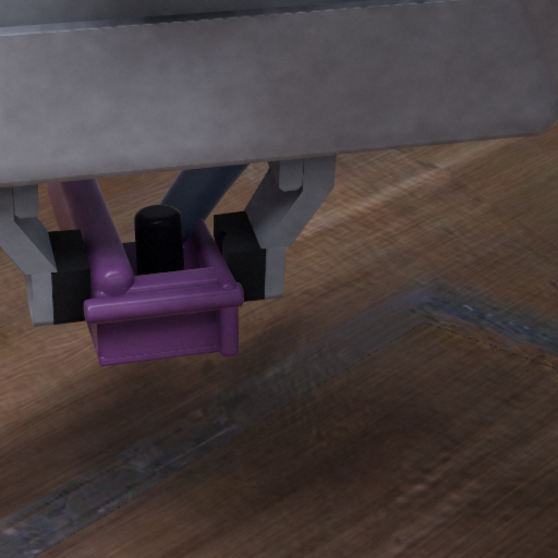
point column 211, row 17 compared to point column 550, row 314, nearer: Point column 211, row 17.
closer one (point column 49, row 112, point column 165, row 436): Point column 49, row 112.
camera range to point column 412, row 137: 38.1cm.
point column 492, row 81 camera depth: 37.6cm.
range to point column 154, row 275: 39.4cm.
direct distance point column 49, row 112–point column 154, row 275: 5.7cm.
